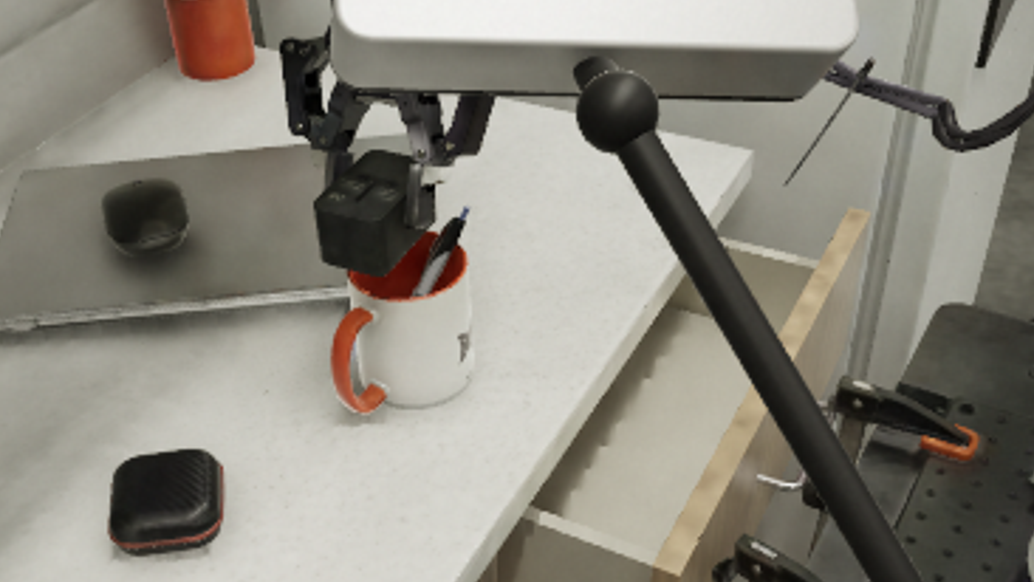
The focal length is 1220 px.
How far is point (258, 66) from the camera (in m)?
1.282
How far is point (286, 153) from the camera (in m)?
1.095
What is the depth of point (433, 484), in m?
0.794
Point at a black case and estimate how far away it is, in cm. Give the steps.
Location: (148, 512)
Opposite edges: (110, 502), (225, 502)
Size in pixels = 225 − 110 = 115 px
True size ≈ 7.1 cm
Depth = focal length × true size / size in pixels = 1220 × 7.1 / 115 = 75.3 cm
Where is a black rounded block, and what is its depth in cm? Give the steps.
Location: (151, 204)
Opposite edges: (105, 226), (185, 206)
Size in pixels = √((185 − 105)² + (226 − 206)²) = 82 px
True size ≈ 6.7 cm
Depth = focal length × true size / size in pixels = 1220 × 6.7 / 82 = 99.7 cm
